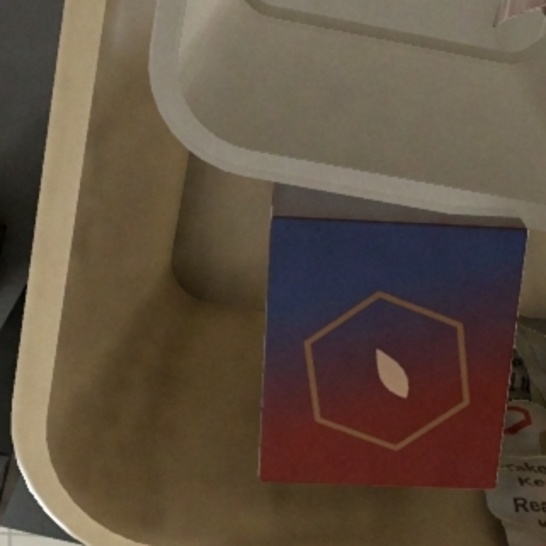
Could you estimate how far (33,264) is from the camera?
0.177 meters

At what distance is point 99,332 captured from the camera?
0.666 ft

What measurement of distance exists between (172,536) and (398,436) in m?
0.050

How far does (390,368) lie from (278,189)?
0.031 metres

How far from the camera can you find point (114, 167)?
183 millimetres

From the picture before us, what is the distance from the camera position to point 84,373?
20.0 centimetres

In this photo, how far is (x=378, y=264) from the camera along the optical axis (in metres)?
0.159

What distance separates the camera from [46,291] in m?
0.178

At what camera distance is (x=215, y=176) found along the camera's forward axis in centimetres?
24.8

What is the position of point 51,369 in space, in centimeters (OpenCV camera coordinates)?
(-3.5, 1.5, 18.4)

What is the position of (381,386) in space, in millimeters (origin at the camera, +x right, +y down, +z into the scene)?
(16, 17, 168)

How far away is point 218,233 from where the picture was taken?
9.97 inches

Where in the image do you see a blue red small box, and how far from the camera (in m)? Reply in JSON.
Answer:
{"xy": [349, 332], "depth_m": 0.164}

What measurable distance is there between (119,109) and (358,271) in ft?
0.156
